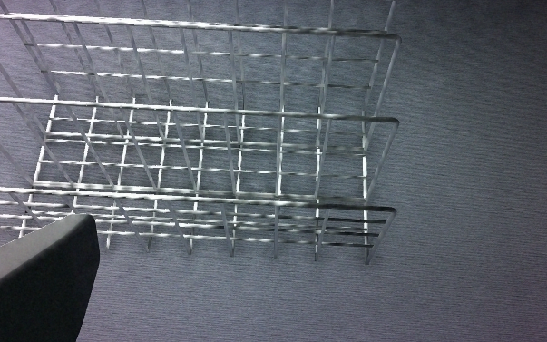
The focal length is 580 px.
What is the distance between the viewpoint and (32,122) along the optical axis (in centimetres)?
43.4

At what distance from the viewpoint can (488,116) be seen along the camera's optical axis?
44.1cm

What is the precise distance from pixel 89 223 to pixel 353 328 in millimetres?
293

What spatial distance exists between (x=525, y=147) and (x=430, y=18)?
135 millimetres

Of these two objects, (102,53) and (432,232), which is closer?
(432,232)

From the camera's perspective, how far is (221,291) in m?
0.379

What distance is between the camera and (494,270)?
38.8 cm

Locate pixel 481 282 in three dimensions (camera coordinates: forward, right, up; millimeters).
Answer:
(384, 139, -75)

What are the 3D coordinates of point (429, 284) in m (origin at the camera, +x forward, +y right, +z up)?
(0.383, 0.104, -0.076)

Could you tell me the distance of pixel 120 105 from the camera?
12.10 inches

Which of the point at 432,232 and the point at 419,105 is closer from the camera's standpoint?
the point at 432,232

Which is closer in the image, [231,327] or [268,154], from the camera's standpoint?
[231,327]

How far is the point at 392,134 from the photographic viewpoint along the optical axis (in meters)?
0.318

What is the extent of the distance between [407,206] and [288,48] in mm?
161

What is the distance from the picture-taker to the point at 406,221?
0.402 meters

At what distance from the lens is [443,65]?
1.514 ft

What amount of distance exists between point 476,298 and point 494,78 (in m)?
0.180
